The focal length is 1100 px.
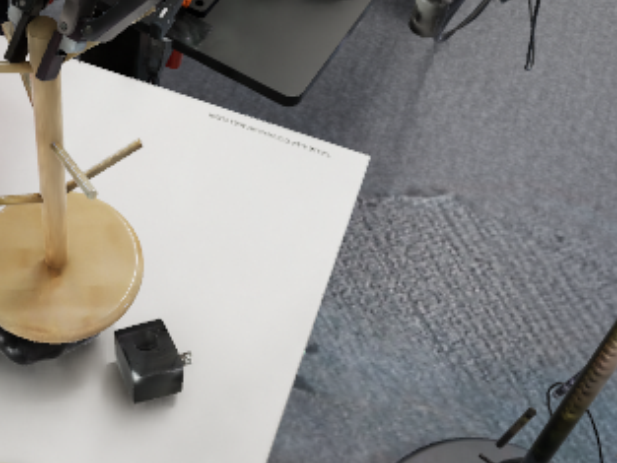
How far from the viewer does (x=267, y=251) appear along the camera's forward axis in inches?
47.14

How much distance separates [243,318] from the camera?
1147 millimetres

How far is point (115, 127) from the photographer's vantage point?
4.125ft

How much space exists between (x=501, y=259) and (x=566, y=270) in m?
0.12

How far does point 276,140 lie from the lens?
4.215 feet

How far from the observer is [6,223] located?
41.55 inches

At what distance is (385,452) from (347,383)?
0.14 m

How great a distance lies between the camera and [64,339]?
1010 mm

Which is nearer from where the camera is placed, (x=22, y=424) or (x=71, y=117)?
(x=22, y=424)

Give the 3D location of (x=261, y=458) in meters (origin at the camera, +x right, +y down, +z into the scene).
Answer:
(-0.046, 0.217, 1.065)

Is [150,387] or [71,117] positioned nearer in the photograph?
[150,387]

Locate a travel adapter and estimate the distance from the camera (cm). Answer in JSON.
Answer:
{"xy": [158, 377], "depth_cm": 104.3}

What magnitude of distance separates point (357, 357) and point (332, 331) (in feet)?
0.21

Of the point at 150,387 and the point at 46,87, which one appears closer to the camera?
the point at 46,87

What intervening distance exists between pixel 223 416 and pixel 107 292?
170 mm

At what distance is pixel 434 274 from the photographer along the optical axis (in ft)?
6.93

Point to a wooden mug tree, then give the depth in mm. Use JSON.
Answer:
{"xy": [30, 264], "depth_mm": 1037}

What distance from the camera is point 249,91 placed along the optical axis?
2.29m

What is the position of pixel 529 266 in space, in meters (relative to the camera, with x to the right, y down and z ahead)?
(0.417, 0.067, 2.159)
